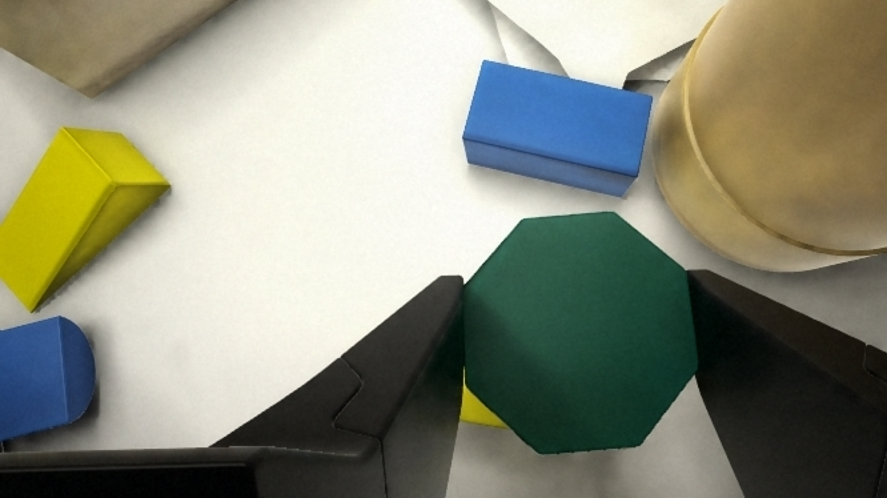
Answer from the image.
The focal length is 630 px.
1. Robot, is the yellow triangle block at (47, 228) under 45 cm from your finger tips?
yes
2. What distance along the pointing axis separates the jaws from the blue block at (584, 120), in centimeters? Reply in plain English.
Still 10.8 cm.
3. Does the blue block at (584, 120) sit on the left-hand side of the gripper in this picture?
no
4. How much do I need to move up or down, in my own frame, to center the gripper on the blue block at (584, 120), in centimeters? Reply in plain English.
Roughly 0.6 cm up.
